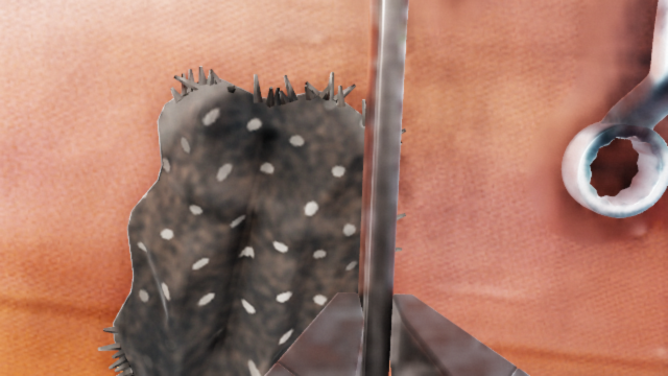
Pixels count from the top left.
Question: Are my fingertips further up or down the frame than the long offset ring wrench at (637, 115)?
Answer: Down.

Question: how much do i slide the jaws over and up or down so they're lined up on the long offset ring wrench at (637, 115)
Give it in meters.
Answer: 0.070 right / 0.032 up

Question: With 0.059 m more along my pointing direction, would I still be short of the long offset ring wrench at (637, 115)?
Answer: No.

